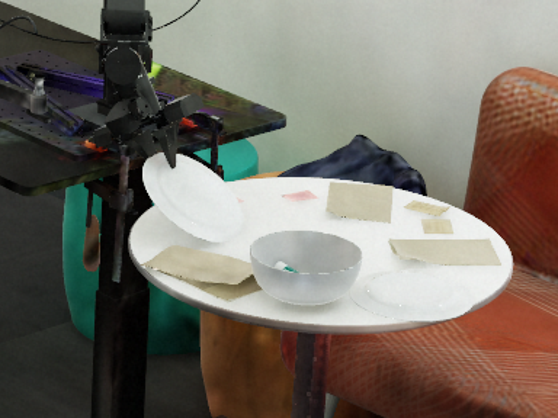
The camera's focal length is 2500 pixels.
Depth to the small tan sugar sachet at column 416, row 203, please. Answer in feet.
13.6 feet
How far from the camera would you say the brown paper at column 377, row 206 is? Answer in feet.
13.5 feet
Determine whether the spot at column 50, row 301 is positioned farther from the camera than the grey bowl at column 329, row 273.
yep
